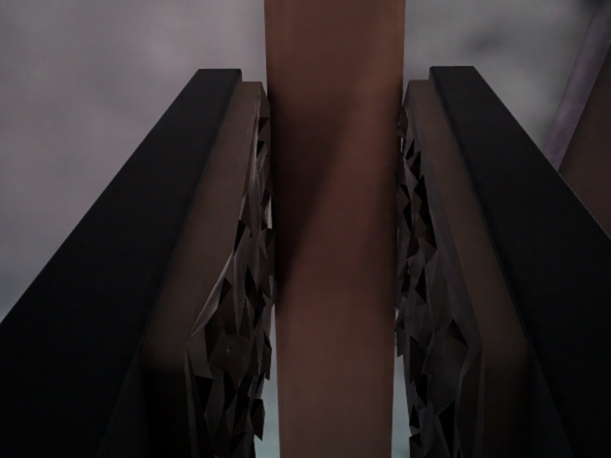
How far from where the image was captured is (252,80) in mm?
122

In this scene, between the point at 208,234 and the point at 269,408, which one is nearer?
the point at 208,234

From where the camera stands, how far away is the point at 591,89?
120mm

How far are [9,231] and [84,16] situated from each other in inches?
1.43

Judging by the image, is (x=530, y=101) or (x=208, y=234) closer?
(x=208, y=234)

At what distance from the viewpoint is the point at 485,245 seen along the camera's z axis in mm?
47

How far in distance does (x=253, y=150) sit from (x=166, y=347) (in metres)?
0.029

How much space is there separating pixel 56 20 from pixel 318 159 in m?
0.058

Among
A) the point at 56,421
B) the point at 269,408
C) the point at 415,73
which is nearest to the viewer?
the point at 56,421

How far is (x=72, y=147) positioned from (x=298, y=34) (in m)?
0.062

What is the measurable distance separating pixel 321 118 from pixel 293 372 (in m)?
0.028

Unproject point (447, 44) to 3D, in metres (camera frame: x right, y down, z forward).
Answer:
(0.020, -0.026, 0.119)

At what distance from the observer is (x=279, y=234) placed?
3.28 inches

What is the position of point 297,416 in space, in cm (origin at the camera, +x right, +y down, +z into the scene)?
(-0.1, 2.0, 9.2)

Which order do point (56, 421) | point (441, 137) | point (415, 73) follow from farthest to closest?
point (415, 73) → point (441, 137) → point (56, 421)

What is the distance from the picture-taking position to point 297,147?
0.080m

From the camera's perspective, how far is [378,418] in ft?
0.301

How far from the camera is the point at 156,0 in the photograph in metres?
0.118

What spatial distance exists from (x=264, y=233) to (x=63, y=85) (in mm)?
60

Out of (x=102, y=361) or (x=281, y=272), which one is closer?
(x=102, y=361)

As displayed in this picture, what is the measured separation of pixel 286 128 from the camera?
0.259 ft

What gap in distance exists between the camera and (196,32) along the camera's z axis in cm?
11.9

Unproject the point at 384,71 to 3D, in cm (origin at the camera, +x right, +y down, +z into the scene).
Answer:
(0.7, -1.4, 7.7)
